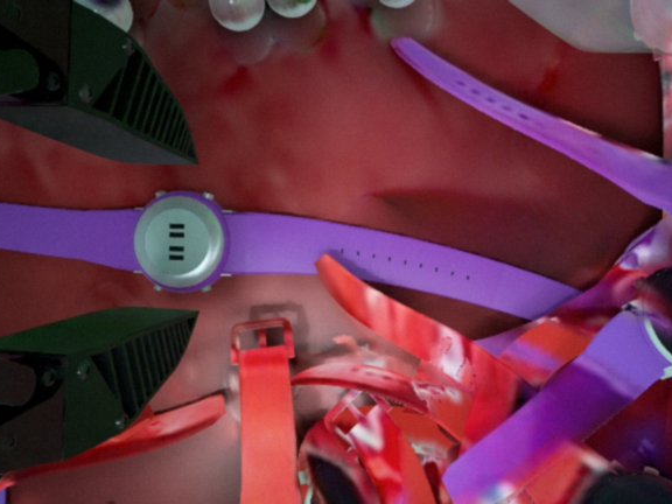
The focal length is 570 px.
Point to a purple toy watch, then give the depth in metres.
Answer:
(146, 239), 0.202 metres

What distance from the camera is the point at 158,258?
202 millimetres

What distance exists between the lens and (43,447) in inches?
4.57

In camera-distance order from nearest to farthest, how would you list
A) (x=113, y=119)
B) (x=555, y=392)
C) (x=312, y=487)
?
(x=113, y=119), (x=555, y=392), (x=312, y=487)

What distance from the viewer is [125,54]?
5.54 inches

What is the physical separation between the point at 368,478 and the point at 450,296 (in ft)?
0.227

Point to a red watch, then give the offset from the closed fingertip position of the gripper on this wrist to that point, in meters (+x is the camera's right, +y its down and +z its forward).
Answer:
(273,411), offset (0.035, 0.057, -0.001)

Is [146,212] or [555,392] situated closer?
[555,392]

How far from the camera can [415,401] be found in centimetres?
17.8

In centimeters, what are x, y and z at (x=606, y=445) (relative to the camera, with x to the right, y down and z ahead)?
(8.4, 6.0, 17.2)

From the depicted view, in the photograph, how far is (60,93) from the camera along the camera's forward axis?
12.2 cm

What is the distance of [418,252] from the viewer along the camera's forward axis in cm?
19.9

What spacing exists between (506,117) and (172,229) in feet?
0.384

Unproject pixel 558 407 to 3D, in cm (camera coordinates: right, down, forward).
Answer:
(6.3, 4.4, 15.8)

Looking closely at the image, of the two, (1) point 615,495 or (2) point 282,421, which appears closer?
(1) point 615,495

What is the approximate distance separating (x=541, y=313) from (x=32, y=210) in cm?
18.7

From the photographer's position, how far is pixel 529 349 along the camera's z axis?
180 mm

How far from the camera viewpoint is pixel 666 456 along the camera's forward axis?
0.163 meters
